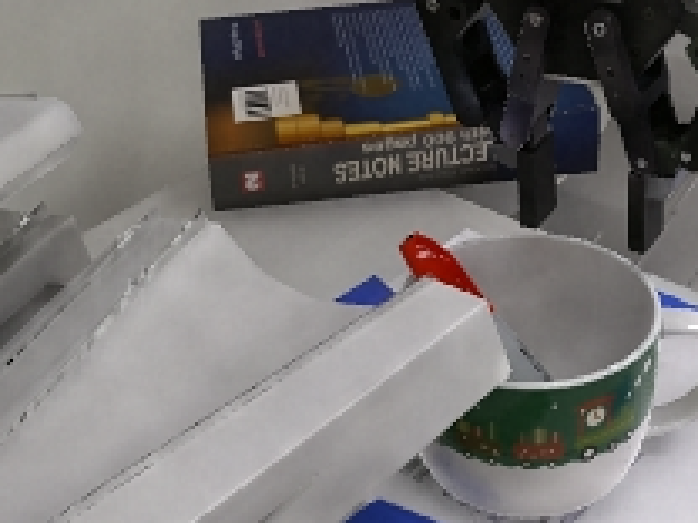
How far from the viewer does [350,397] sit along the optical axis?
0.496 m

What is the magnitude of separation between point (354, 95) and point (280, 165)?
77 millimetres

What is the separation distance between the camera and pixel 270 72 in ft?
3.390

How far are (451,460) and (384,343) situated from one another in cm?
20.3

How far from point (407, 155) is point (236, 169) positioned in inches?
4.06

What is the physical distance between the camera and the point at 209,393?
57.1cm

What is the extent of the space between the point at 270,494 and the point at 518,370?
0.285m

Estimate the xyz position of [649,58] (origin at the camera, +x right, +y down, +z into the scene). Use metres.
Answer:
(0.111, -0.075, 0.581)

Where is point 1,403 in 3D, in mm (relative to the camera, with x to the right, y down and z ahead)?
(-125, 51, 592)

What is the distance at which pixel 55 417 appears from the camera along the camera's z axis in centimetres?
58.2

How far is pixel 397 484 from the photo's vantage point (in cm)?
76.1

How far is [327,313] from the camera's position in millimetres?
598

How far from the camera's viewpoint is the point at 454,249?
0.761m

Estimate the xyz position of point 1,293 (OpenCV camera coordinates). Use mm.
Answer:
(-145, 13, 682)

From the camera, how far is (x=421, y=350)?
516 millimetres

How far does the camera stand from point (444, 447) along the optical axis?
0.712m
